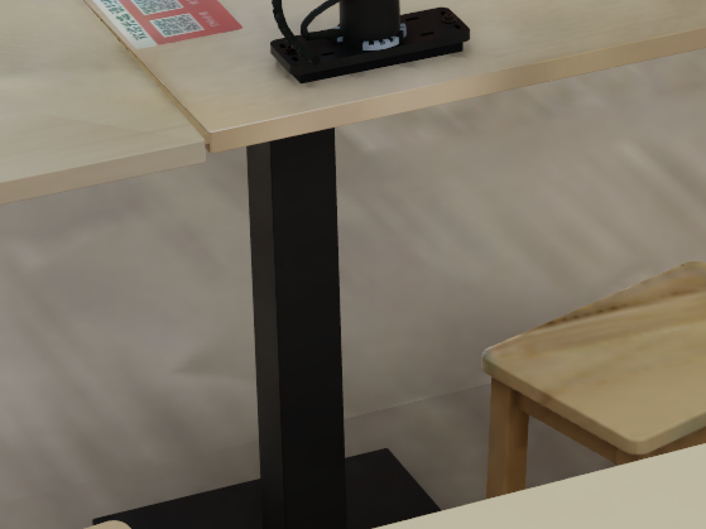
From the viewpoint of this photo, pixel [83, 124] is 412 cm away.
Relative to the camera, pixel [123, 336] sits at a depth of 527 cm.
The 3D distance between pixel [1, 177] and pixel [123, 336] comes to 126 cm.
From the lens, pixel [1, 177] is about 402 cm away.
